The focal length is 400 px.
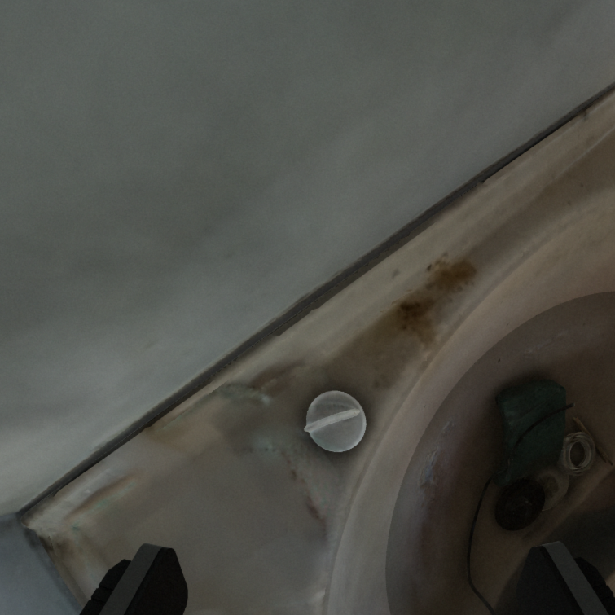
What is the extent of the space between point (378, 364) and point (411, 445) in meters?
0.121

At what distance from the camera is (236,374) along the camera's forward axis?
15.6cm

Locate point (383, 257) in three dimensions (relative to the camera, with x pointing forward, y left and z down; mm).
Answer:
(159, -31, -20)

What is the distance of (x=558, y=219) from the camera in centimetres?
17.7

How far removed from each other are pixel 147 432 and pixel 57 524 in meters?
0.090

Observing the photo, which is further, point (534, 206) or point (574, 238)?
point (574, 238)

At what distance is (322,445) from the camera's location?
153 millimetres

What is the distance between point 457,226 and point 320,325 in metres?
0.075

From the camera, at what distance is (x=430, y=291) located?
6.91 inches

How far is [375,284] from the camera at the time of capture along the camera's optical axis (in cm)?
16.2

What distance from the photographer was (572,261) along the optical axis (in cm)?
23.4

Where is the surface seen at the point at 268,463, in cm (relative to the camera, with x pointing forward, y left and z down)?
(16.6, 1.8, 6.8)

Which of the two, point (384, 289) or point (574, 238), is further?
point (574, 238)

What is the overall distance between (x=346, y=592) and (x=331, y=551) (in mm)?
75

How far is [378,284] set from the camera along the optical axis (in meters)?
0.163

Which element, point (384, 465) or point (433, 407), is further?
point (433, 407)

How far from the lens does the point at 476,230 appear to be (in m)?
0.173
